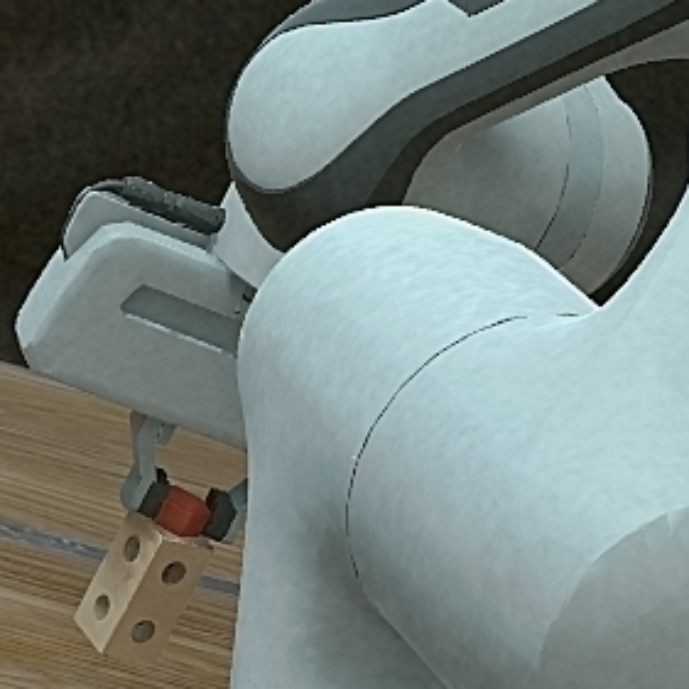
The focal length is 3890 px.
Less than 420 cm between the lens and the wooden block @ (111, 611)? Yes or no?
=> Yes
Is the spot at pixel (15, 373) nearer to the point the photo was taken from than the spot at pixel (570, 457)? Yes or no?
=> No
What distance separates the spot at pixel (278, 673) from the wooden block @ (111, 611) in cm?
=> 53
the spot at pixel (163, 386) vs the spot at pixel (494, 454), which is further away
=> spot at pixel (163, 386)
